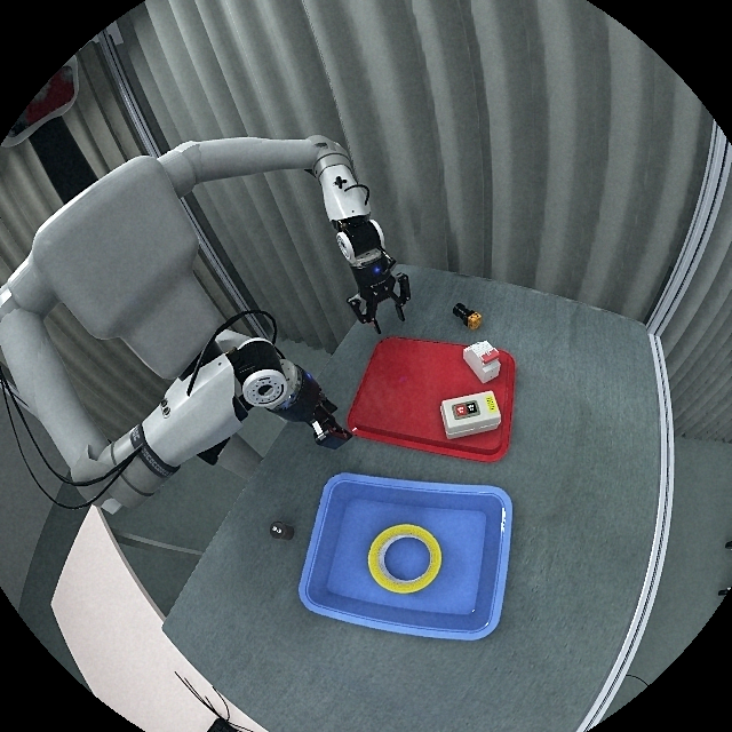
camera range to the yellow tape located at (x=382, y=580) ... 0.353 m.
the off-white switch box located at (x=475, y=407) camera depth ... 0.466 m.
farther from lens, pixel (x=343, y=260) or the red tray located at (x=405, y=386) ... Pixel (x=343, y=260).
more distant of the white circuit breaker located at (x=483, y=353) / pixel (x=205, y=508) ... Pixel (x=205, y=508).
pixel (x=396, y=690) vs pixel (x=128, y=379) closest ... Pixel (x=396, y=690).
depth order pixel (x=185, y=270) vs pixel (x=109, y=419) - farther ... Pixel (x=109, y=419).
range the yellow tape located at (x=382, y=580) to the red tray located at (x=405, y=386) ... 0.365 m.
distance from camera to pixel (x=170, y=420) ... 0.285 m.
